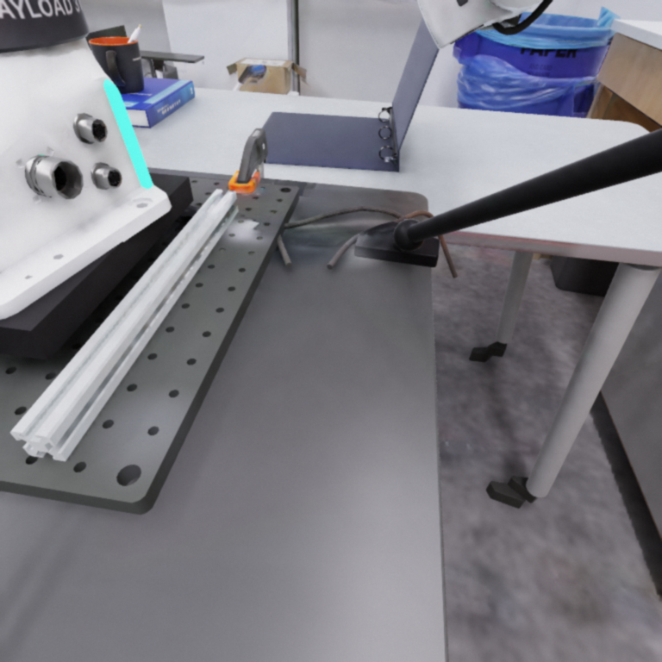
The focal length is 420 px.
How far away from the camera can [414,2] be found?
2.010 meters

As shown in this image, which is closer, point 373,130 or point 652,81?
point 373,130

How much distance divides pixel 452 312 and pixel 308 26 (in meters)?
1.690

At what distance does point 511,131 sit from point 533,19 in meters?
0.519

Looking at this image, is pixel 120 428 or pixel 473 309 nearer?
pixel 120 428

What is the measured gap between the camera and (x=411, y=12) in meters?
2.037

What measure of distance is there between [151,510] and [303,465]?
7.7 cm

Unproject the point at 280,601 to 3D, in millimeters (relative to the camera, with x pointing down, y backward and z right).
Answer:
(113, -175, -21)

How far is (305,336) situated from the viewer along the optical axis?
29.5 centimetres

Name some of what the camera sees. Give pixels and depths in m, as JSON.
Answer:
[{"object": "dark blue binder", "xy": [296, 133], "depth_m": 0.804}]

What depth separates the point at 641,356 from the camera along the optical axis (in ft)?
3.445

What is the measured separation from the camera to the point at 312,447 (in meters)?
0.229

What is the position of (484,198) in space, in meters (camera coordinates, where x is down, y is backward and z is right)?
(-0.073, -0.230, 0.084)

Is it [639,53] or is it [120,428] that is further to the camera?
[639,53]

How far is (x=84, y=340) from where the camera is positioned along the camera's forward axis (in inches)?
10.54

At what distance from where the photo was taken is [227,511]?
20.2 centimetres

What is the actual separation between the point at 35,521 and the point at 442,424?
3.772 ft

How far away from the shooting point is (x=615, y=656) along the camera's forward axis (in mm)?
832
